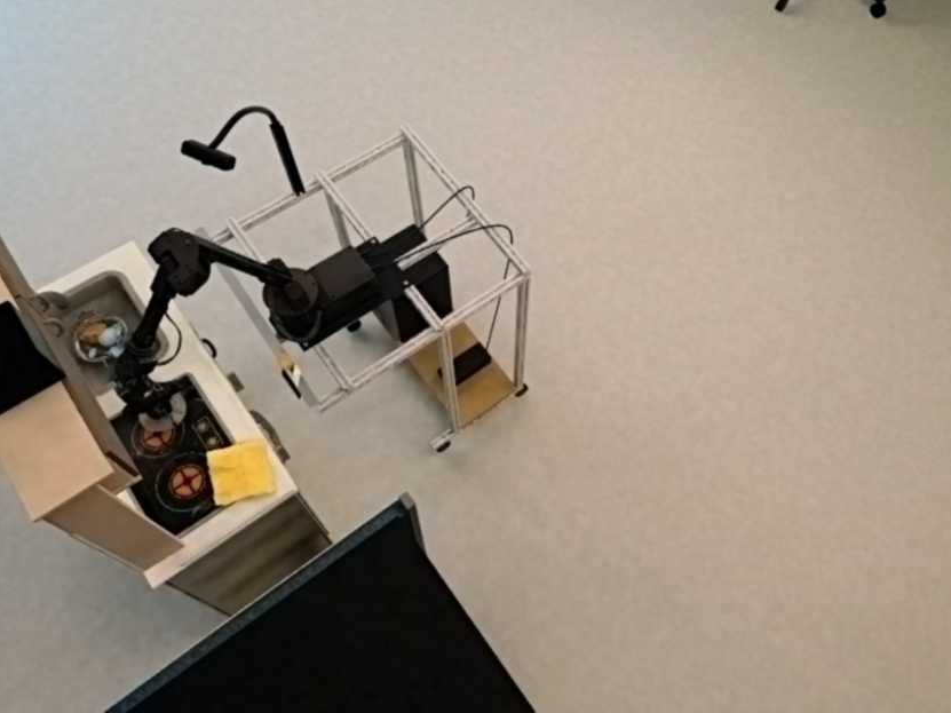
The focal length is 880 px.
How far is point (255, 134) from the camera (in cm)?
281.0
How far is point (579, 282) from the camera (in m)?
2.654
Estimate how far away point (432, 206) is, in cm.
273.7
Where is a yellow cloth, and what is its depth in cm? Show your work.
Position in the image: (237, 473)
Opposite edges: (234, 445), (245, 497)
Size in pixels = sqrt((245 - 234)**2 + (497 - 445)**2) = 53 px
Actual size ~ 10.1 cm
Depth = focal length * actual size / size in pixels = 880 * 10.1 / 53 = 167.7 cm
